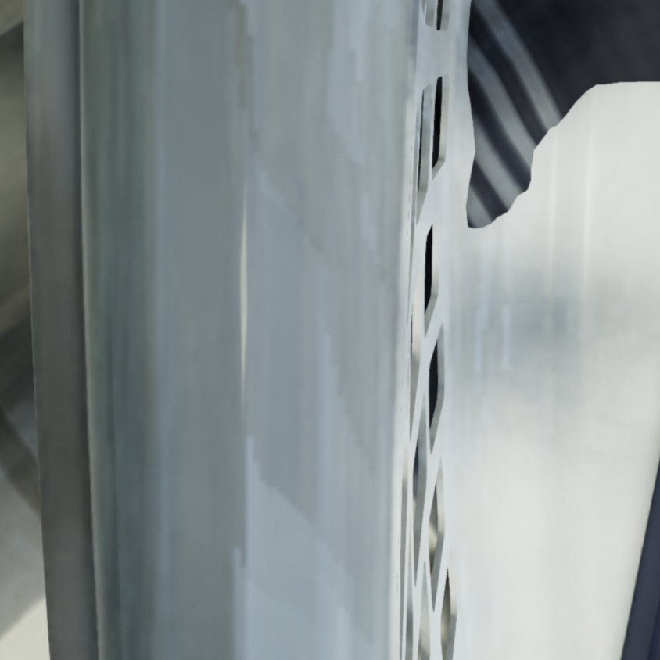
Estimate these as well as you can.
Need the closer of the spot at pixel 407,502 and the white laundry basket at 191,34 to the camera.
The white laundry basket at 191,34
Which object lies further away from the lens, the spot at pixel 472,610 or the spot at pixel 438,174?
The spot at pixel 472,610
Where along the depth axis is the spot at pixel 179,154, counting from the camera?
About 6.9 centimetres
From where this photo was taken, how far away is the spot at pixel 371,310?
About 7.4 centimetres
